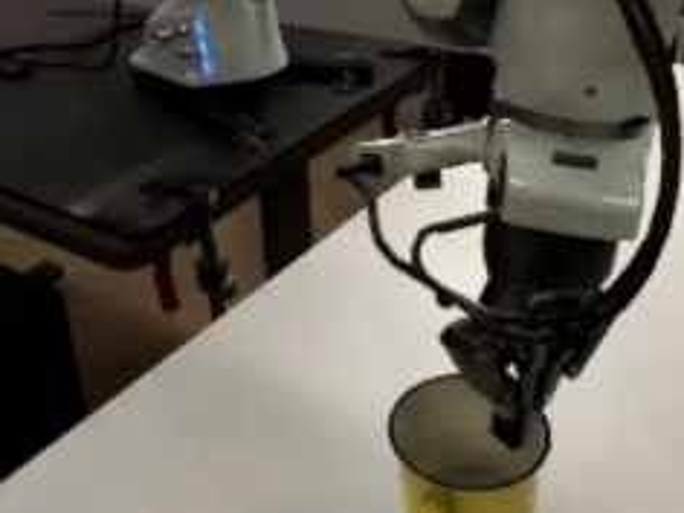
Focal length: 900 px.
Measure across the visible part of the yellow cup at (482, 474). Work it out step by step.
Actual span: about 8.9 cm
Edge pixels: (397, 487), (541, 466)
Span in pixels = sqrt((541 - 397)^2 + (487 - 466)^2) = 146 px
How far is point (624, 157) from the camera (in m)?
0.445
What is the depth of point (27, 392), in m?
1.576
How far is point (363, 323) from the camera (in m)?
0.860
